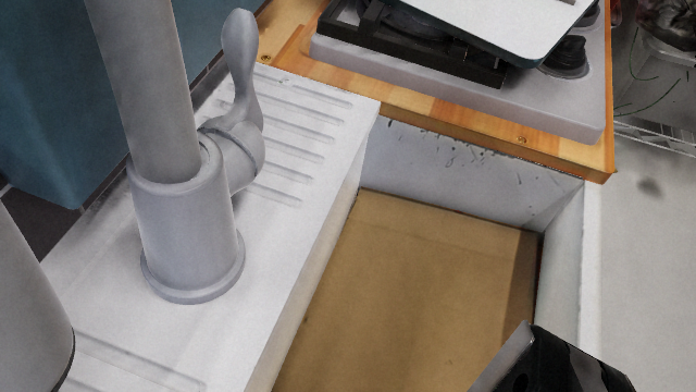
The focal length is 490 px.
[request] What's nearer the camera in this picture, the grey faucet spout near (x=139, y=37) or the surface at (x=186, y=21)? Use a full sentence.
[reply] Comparing the grey faucet spout near (x=139, y=37) and the surface at (x=186, y=21), the smaller distance from the camera belongs to the grey faucet spout near (x=139, y=37).
[request] Who's farther from the camera here, the faucet handle near (x=246, y=125) or the surface at (x=344, y=351)? Use a full sentence.
[reply] Between the faucet handle near (x=246, y=125) and the surface at (x=344, y=351), the greater distance from the camera belongs to the surface at (x=344, y=351).
[request] Can you measure the grey faucet spout near (x=139, y=37) to the faucet handle near (x=246, y=125) (m)? Use a full sentence.
[reply] The direct distance between the grey faucet spout near (x=139, y=37) and the faucet handle near (x=246, y=125) works out to 0.091 meters.
[request] what is distance of the surface at (x=32, y=354) to the camera
I need it in m. Use a full sentence.
[reply] From where the picture was taken, the surface at (x=32, y=354) is about 0.080 meters away.
[request] The surface at (x=117, y=24) is how far from the camera (m)? Use a full sentence.
[reply] From the viewpoint of this photo, the surface at (x=117, y=24) is 0.129 meters away.
[request] In terms of distance to the camera, which is greater: the surface at (x=34, y=243) or the surface at (x=480, y=273)? Use a full sentence.
[reply] Comparing the surface at (x=480, y=273) and the surface at (x=34, y=243), the more distant object is the surface at (x=480, y=273).
[request] Straight-line distance, the surface at (x=344, y=351) to the surface at (x=34, y=243) (m)? Use a full sentence.
[reply] The direct distance between the surface at (x=344, y=351) and the surface at (x=34, y=243) works out to 0.191 meters.
[request] Estimate the camera's range to the surface at (x=166, y=119). I need it in m. Use a full sentence.
[reply] The depth at the surface at (x=166, y=119) is 0.158 meters.
